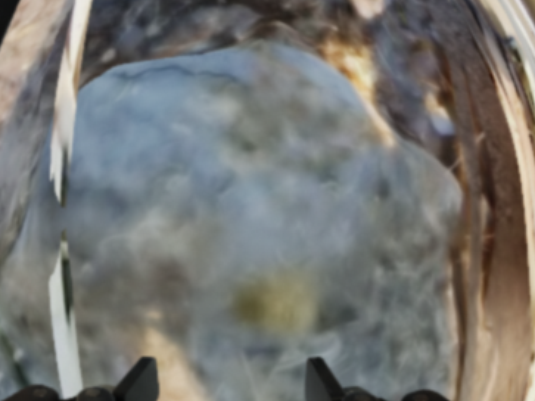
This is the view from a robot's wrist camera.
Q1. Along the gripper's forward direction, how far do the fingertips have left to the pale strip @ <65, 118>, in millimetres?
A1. Still 88 mm.

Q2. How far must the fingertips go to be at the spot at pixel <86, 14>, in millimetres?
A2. Close to 379 mm.

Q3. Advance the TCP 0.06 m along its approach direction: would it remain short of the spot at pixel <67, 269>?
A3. Yes

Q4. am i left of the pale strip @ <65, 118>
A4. No

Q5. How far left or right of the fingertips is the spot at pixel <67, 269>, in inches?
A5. Just about 5.7 in left.

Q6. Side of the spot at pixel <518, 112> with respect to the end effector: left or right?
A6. It's right for the spot at pixel <518, 112>.

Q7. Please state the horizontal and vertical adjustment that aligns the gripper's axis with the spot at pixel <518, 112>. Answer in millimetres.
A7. Go 367 mm right and 222 mm up.

